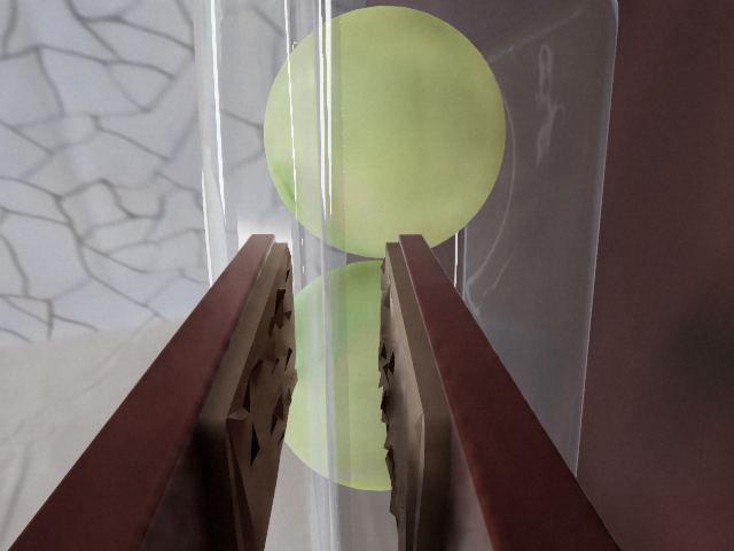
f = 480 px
Which of the two, point (733, 0) or point (626, 293), is further from the camera?

point (626, 293)

Judging from the image, how far is point (686, 286) from point (626, 293)? Answer in inches. Leave out the unit.

0.6

Please report the distance between the lens and point (630, 432). Answer in inches. Leave out the unit.

4.1

What's the camera depth reading for point (686, 286)? Answer in inches. Leave out the unit.

3.5

For this image, is point (614, 304) less than 5 in away from the camera?

yes

Would you say point (677, 153) is behind point (508, 437), depth-wise, from the camera's view?

yes

